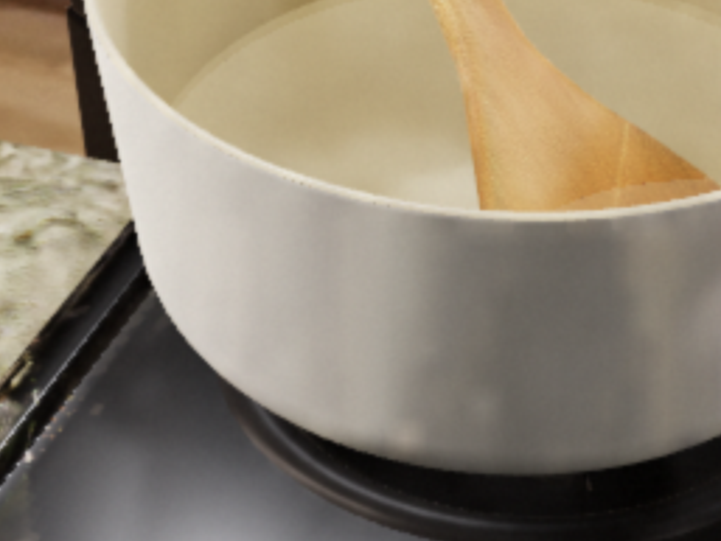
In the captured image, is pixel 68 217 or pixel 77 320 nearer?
pixel 77 320

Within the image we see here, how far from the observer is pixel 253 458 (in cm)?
63.3

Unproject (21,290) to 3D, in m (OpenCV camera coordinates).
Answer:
(-0.128, 0.007, 0.786)

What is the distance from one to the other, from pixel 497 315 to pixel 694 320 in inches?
2.04

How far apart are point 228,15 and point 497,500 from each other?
183 mm

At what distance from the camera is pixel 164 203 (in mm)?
566

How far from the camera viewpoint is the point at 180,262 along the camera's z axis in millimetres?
577

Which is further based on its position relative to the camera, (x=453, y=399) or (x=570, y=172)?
(x=570, y=172)

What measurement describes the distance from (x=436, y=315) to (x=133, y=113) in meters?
0.099

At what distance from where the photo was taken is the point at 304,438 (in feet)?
2.088

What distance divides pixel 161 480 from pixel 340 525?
0.058 meters

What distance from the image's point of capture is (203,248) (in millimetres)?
559

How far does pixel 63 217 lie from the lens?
822 mm

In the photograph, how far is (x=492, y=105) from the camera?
64.1cm

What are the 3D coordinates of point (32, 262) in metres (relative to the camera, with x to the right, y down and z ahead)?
(-0.126, -0.003, 0.799)

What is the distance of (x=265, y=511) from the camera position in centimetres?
61.5
